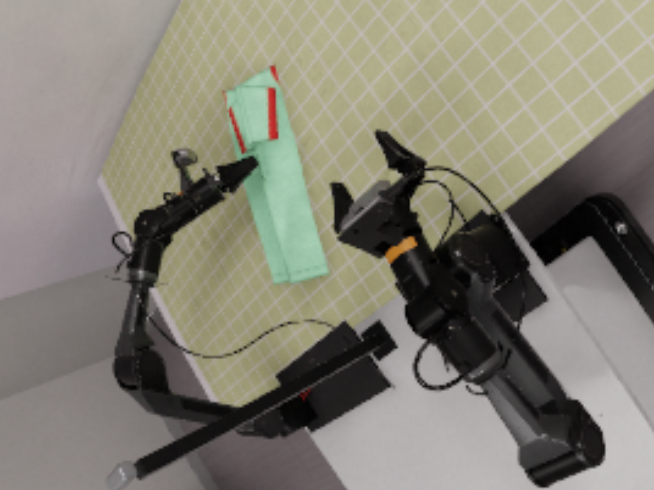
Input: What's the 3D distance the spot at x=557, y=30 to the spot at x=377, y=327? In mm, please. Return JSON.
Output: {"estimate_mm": 582}
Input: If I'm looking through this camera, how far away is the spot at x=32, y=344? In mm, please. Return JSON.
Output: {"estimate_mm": 2409}
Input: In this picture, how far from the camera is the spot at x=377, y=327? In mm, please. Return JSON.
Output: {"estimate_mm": 1018}
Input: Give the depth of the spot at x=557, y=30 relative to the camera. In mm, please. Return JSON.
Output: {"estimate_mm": 683}
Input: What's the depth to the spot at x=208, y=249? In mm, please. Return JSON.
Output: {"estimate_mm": 1315}
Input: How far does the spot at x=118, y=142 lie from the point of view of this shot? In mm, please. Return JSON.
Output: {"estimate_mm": 1509}
